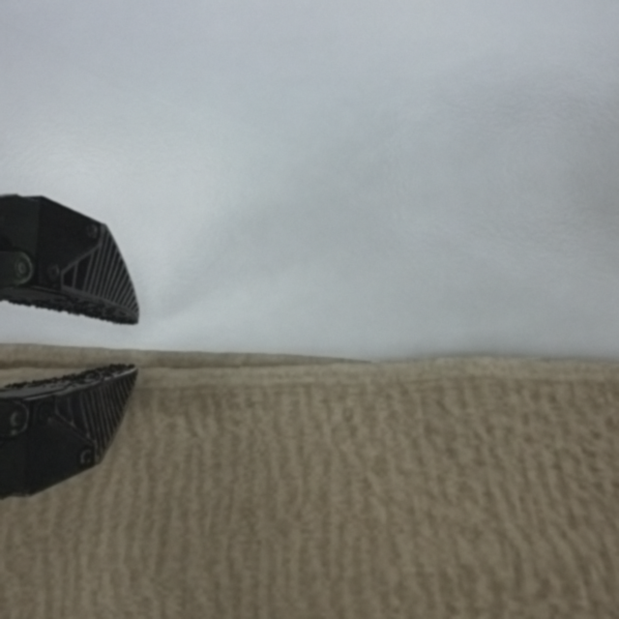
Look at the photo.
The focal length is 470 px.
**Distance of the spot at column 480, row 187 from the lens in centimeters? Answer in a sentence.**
The spot at column 480, row 187 is at a depth of 22.3cm.

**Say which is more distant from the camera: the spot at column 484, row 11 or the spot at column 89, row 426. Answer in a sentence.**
Of the two, the spot at column 484, row 11 and the spot at column 89, row 426, the farther is the spot at column 484, row 11.

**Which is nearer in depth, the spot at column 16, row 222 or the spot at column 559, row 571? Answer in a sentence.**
Of the spot at column 559, row 571 and the spot at column 16, row 222, the one nearer the lens is the spot at column 16, row 222.

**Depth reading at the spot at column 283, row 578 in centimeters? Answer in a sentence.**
The estimated depth of the spot at column 283, row 578 from the camera is 15.7cm.

